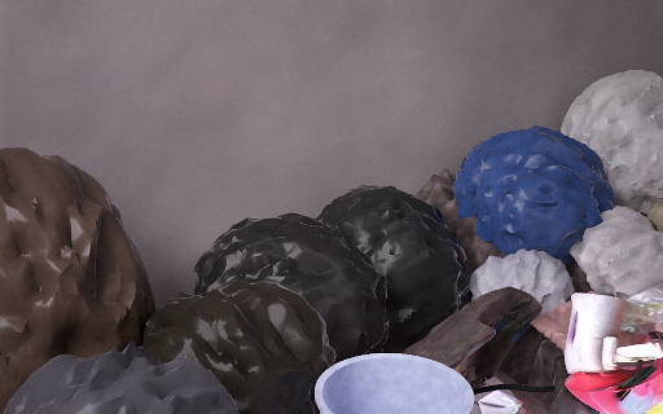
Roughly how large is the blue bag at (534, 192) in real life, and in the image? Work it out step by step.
Real size ≈ 29.2 cm
Edges: (472, 148), (585, 229)
Apparent size = √((585 − 472)² + (229 − 148)²) = 139 px
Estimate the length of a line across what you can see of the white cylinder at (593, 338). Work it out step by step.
Real size ≈ 14.5 cm
Edges: (590, 371), (599, 295)
Apparent size = √((599 − 590)² + (371 − 295)²) = 77 px
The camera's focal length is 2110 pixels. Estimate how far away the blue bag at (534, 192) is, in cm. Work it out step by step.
Distance from the camera = focal length × real size ÷ apparent size = 2110 × 29.2 ÷ 139 = 443.3 cm
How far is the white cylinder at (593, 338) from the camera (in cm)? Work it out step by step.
Distance from the camera = focal length × real size ÷ apparent size = 2110 × 14.5 ÷ 77 = 397.3 cm
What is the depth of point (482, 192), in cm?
421.2
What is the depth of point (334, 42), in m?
4.162
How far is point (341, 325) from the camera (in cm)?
386.8
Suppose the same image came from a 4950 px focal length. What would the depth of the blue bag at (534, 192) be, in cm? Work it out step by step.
Distance from the camera = focal length × real size ÷ apparent size = 4950 × 29.2 ÷ 139 = 1039.9 cm
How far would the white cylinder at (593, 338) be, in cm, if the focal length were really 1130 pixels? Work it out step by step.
Distance from the camera = focal length × real size ÷ apparent size = 1130 × 14.5 ÷ 77 = 212.8 cm
